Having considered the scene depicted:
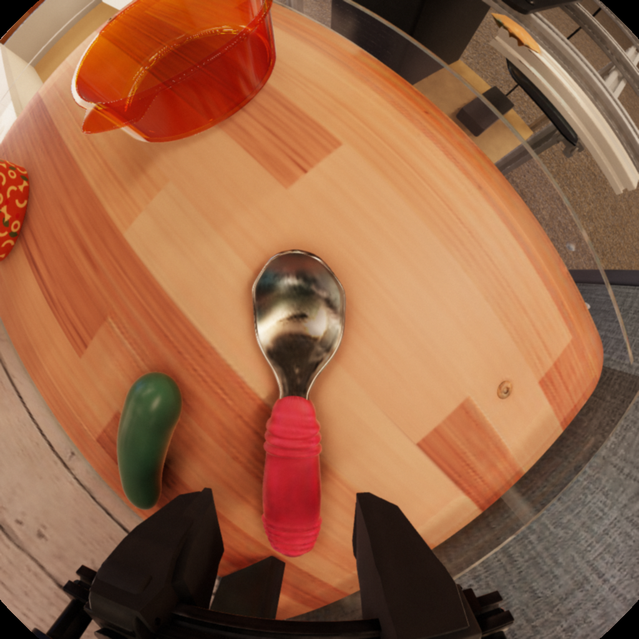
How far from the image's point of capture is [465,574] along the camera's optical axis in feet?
0.354

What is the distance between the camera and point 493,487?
11.0 cm

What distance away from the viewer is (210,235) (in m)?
0.101

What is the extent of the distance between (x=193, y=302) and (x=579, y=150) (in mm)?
252

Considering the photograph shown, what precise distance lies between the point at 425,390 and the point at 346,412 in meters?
0.032

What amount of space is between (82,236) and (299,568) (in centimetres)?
19.7

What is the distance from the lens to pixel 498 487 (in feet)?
0.362

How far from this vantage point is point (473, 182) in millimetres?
99

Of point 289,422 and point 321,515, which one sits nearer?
point 289,422

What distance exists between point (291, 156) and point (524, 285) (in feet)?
0.355

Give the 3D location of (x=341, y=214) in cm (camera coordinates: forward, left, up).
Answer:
(10.1, -0.8, 3.8)

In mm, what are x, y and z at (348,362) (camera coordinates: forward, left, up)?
(105, -11, -16)

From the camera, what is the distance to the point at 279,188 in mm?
100

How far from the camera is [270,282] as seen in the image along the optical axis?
0.096 meters

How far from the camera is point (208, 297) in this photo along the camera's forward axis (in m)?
0.103
